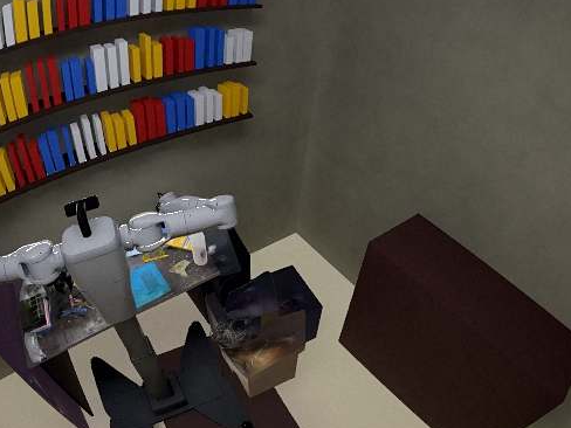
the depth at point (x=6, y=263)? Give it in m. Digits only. 1.03
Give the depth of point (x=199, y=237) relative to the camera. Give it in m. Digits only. 1.69
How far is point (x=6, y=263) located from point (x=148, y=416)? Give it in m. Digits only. 1.26
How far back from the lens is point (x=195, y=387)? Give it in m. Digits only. 1.98
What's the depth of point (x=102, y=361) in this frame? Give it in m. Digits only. 2.04
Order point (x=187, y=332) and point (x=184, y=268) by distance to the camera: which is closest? point (x=184, y=268)
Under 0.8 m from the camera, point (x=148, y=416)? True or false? False.
